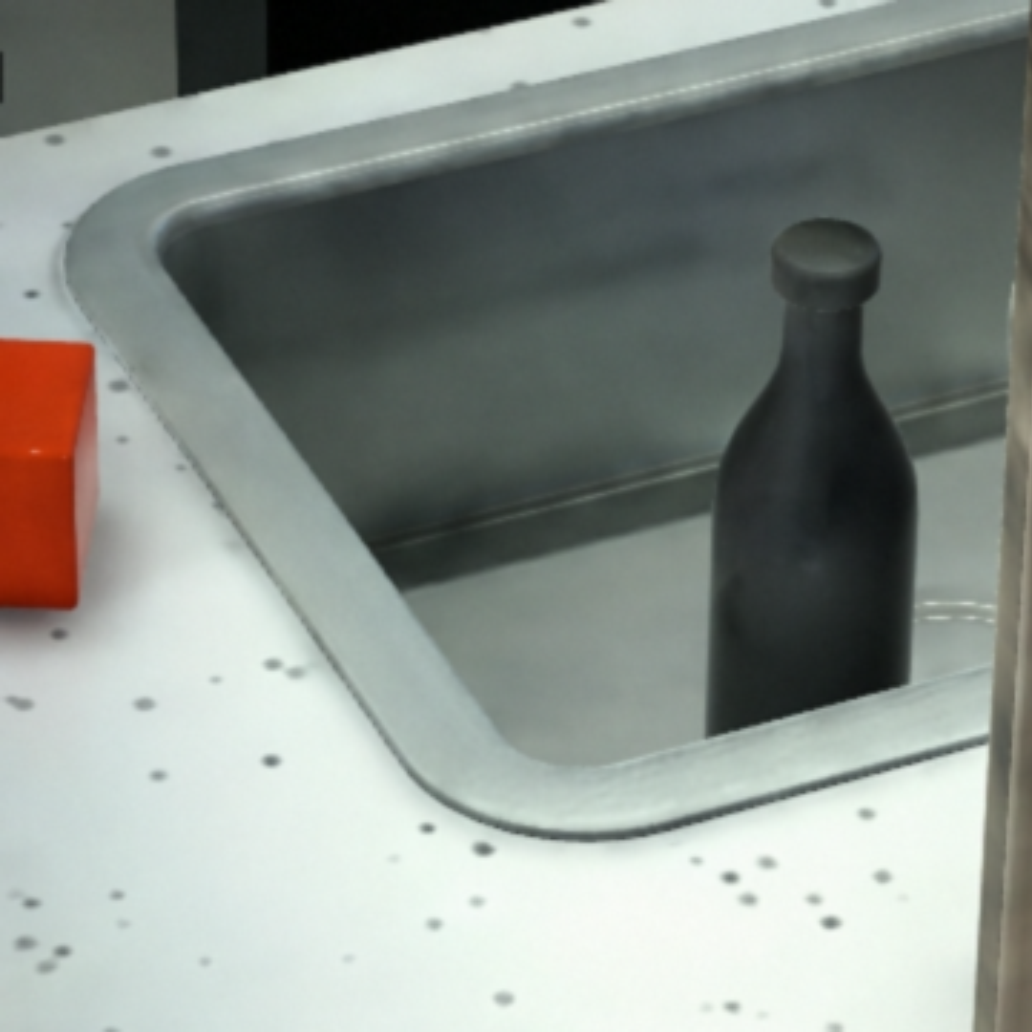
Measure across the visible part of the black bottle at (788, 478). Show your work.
Real size ≈ 3.1 cm
Opposite edges: (716, 476), (916, 484)
Apparent size = √((916 − 716)² + (484 − 476)²) = 200 px
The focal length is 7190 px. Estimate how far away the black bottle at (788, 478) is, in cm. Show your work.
Depth = focal length × real size / apparent size = 7190 × 3.1 / 200 = 111.4 cm
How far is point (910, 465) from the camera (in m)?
1.10
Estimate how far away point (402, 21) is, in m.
1.44
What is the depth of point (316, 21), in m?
1.43
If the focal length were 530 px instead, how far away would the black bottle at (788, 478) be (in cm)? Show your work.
Depth = focal length × real size / apparent size = 530 × 3.1 / 200 = 8.2 cm
